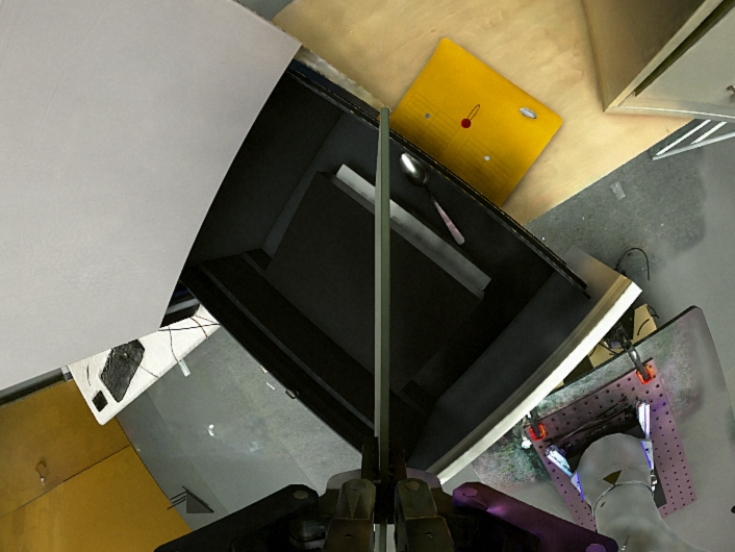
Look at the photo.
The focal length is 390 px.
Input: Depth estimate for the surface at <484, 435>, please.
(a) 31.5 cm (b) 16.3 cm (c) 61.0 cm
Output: (a)
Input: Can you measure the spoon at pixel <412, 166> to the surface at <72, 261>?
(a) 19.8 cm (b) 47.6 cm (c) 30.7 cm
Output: (b)
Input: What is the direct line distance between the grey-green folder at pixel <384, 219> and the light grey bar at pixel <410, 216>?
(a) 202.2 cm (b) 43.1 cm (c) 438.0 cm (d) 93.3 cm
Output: (b)
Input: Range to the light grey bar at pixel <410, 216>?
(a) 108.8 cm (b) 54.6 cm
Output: (b)
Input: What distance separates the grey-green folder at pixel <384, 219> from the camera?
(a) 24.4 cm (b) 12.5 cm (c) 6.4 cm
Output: (b)
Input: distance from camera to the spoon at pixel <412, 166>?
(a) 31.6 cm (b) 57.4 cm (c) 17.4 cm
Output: (b)
